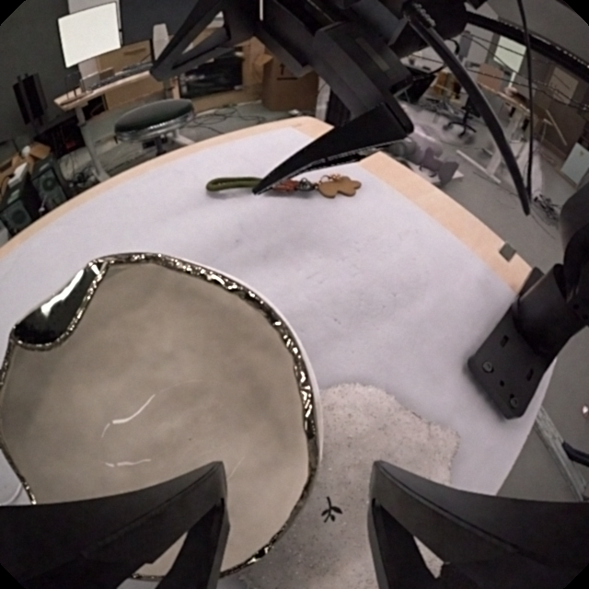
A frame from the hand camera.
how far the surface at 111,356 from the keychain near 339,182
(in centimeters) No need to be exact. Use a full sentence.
The distance from the surface at 111,356 to the keychain near 339,182 is 29 centimeters.

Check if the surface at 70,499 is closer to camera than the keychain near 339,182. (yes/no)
Yes.

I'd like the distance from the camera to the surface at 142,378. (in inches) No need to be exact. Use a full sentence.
The surface at 142,378 is at a depth of 6 inches.

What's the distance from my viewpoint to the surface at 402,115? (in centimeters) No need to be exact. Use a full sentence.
The camera sees the surface at 402,115 at a depth of 10 centimeters.

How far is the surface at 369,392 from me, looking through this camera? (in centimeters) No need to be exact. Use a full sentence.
In camera coordinates, the surface at 369,392 has a depth of 15 centimeters.

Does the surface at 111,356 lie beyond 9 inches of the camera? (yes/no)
No.

